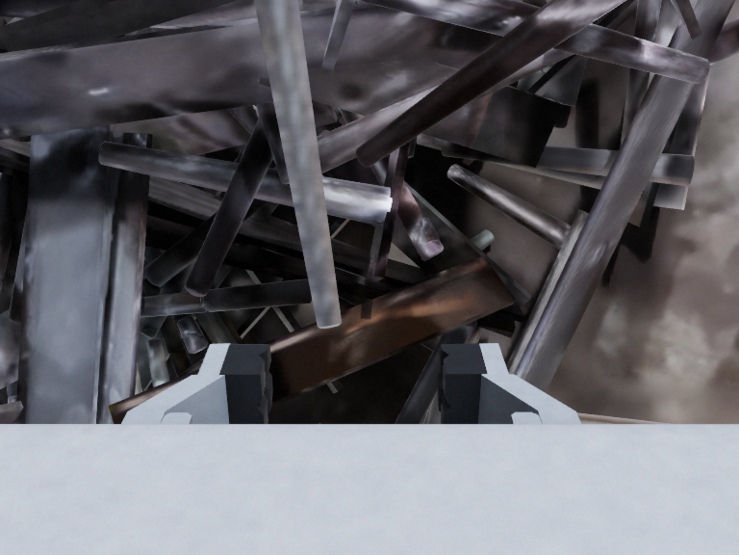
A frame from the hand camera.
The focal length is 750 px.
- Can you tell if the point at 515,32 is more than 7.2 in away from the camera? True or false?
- true
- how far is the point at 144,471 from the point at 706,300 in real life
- 18.0 in
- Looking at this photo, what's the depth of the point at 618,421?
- 18.2 in
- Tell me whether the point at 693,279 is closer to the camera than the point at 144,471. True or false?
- false
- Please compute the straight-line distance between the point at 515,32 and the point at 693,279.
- 10.1 in
